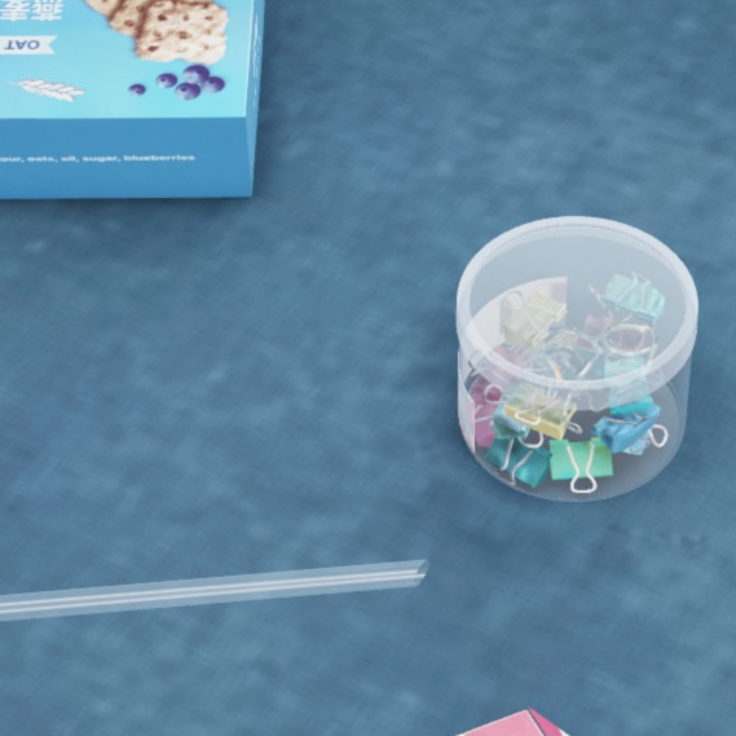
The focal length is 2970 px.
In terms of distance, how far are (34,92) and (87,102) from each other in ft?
0.08

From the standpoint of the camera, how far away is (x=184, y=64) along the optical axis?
1.34 m

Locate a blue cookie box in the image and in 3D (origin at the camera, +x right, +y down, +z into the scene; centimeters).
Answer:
(146, 48), at (-10.0, -14.5, 134.7)

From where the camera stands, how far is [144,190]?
4.428 ft

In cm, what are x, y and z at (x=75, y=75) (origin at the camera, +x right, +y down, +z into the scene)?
(-13.2, -13.2, 133.6)

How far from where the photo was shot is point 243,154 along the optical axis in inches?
52.45

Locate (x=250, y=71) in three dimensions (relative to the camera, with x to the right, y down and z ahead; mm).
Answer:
(-53, -134, 1343)

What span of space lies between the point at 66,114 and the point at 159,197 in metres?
0.06

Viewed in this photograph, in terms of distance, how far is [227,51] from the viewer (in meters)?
1.34

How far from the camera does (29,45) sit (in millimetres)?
1351

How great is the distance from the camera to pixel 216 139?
132.6cm

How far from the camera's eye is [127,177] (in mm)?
1344

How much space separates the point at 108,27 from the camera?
135.8 cm

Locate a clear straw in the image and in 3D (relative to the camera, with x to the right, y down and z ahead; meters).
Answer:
(157, 598), at (-0.084, 0.092, 1.186)
